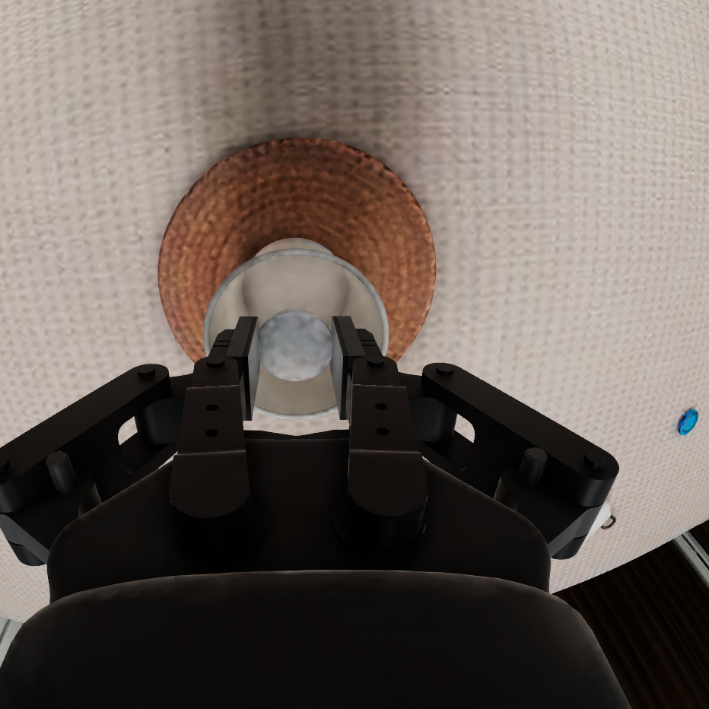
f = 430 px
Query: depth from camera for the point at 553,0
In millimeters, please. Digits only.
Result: 181
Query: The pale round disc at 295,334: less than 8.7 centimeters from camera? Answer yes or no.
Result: No.
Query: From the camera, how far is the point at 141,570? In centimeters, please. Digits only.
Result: 5.2
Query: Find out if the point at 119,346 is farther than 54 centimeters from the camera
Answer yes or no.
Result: No.
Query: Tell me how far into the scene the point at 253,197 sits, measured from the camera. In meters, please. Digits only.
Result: 0.207
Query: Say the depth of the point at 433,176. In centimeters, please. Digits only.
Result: 22.2
